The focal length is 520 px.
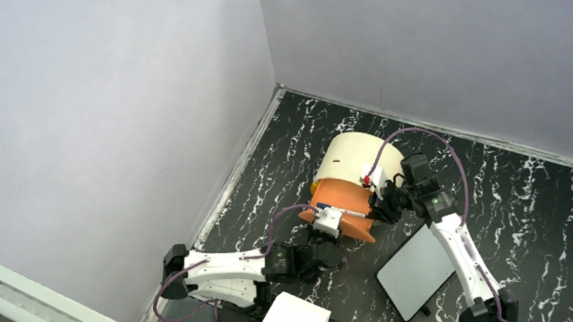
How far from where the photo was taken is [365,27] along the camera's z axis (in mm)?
1483

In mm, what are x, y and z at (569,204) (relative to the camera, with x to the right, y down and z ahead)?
(843, 129, 1535)

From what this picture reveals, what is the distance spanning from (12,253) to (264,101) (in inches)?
42.49

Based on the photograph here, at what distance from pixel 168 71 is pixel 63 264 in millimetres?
514

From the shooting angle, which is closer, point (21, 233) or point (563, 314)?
point (21, 233)

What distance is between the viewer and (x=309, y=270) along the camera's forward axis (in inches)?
45.68

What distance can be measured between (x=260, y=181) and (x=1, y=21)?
3.244 feet

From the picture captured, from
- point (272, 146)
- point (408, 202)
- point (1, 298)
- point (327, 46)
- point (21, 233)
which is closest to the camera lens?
point (1, 298)

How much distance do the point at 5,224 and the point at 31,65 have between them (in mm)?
285

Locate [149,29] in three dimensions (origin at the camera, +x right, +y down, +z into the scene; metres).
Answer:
(-0.310, -0.296, 1.164)

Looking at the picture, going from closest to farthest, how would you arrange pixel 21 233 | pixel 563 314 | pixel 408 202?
pixel 21 233
pixel 408 202
pixel 563 314

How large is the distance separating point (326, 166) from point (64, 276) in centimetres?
71.3

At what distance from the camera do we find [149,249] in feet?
4.679

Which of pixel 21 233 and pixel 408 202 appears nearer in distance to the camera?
pixel 21 233

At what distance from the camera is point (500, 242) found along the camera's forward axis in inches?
58.90

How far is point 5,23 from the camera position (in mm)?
820

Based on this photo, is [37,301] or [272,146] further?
[272,146]

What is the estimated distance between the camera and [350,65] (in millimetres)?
1650

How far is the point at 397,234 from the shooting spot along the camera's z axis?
154.1 centimetres

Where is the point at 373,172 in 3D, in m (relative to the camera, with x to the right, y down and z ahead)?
(0.199, 0.026, 1.177)

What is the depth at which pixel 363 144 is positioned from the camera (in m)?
1.421

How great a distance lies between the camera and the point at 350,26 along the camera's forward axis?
4.937 ft

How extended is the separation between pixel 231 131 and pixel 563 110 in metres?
0.997
